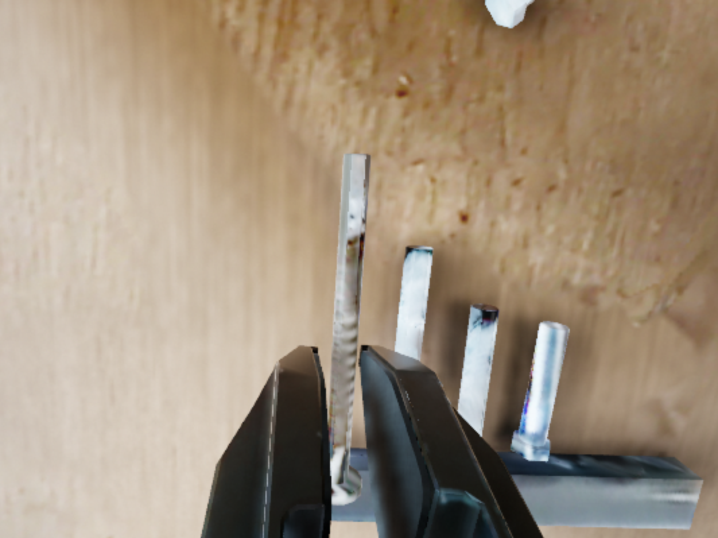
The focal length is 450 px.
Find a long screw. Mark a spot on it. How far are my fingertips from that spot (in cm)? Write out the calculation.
Where the fingertips would meet: pixel (342, 354), depth ≈ 10.9 cm
Long screw: pixel (353, 231), depth ≈ 9.8 cm
Forward = object depth − fingertip depth = 9.8 − 10.9 = -1.1 cm
Right of the fingertips ≈ 0.2 cm
Down from the fingertips ≈ -2.9 cm
Distance = √(forward² + right² + down²) = √((-1.1)² + 0.2² + (-2.9)²) = 3.1 cm
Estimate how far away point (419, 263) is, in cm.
12.2
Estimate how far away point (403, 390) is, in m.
0.07
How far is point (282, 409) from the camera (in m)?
0.07
